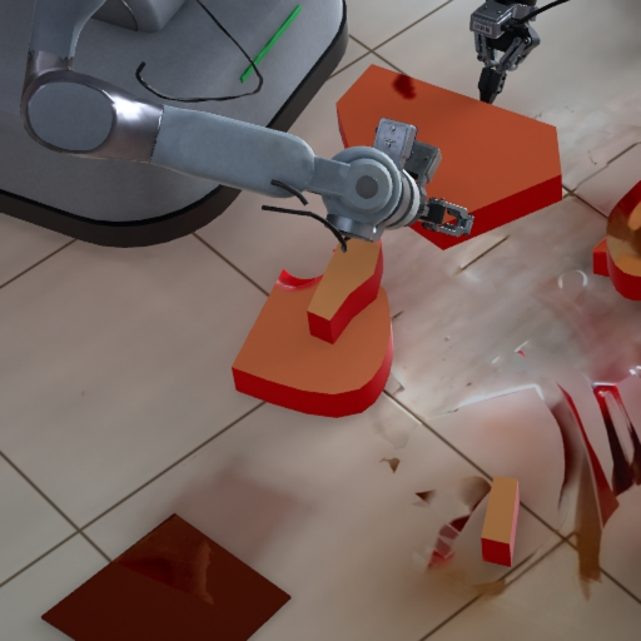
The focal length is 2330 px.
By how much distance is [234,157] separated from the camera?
2653 mm

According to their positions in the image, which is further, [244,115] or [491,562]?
[244,115]

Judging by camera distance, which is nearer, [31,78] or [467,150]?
[31,78]

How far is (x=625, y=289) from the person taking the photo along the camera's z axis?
295.3cm

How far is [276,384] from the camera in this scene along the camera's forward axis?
2.930 metres

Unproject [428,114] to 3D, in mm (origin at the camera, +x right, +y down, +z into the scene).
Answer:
(144, -274, 3100)

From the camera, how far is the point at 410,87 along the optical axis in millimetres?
3142

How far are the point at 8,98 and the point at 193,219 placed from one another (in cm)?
29.2

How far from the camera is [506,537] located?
2731mm

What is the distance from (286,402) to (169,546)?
0.254 m

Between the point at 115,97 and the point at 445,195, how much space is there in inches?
21.32

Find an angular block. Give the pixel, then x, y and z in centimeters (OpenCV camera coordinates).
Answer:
(329, 314), at (1.2, -0.7, 293.1)

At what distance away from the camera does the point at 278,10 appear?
3113mm

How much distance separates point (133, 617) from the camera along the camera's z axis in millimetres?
2757

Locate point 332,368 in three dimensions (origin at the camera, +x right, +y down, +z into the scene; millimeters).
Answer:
(15, 61, 2932)

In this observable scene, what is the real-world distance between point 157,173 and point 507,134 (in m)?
0.463

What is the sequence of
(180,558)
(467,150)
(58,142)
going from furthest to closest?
(467,150) > (180,558) > (58,142)

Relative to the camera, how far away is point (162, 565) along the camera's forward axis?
2.804 metres
